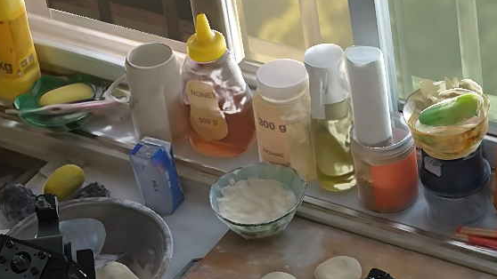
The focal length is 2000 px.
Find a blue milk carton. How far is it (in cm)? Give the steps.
Position in the image: (158, 187)
Opposite edges: (146, 136), (166, 214)
Apparent span = sqrt((166 - 146)**2 + (214 - 136)**2) = 81 px
Real span ~ 11.3 cm
Depth = focal length * real span / apparent span = 2000 * 11.3 / 81 = 279.0 cm
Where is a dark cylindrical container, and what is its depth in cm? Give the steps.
Position in the image: (452, 199)
Opposite edges: (423, 189), (489, 184)
Apparent span = sqrt((489 - 423)**2 + (189 - 184)**2) = 66 px
Real span ~ 8.7 cm
Depth = focal length * real span / apparent span = 2000 * 8.7 / 66 = 263.6 cm
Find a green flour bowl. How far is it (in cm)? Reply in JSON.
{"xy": [272, 203], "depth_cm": 267.9}
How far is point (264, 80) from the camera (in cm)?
266.3
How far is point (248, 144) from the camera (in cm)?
280.4
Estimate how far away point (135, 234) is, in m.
2.679
